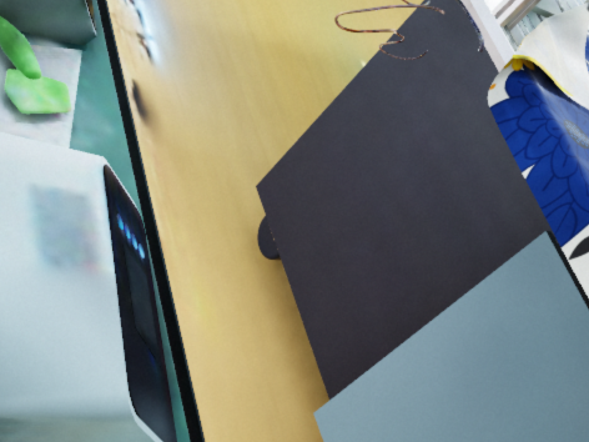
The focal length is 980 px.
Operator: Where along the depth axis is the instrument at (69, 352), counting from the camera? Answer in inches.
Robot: About 22.3 in
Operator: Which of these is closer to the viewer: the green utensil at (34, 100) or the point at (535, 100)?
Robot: The green utensil at (34, 100)
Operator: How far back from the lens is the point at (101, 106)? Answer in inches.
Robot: About 32.7 in
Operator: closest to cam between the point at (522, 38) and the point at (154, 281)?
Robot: The point at (154, 281)
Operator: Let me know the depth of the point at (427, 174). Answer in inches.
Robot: About 62.7 in
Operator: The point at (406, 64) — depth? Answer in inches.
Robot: About 65.1 in
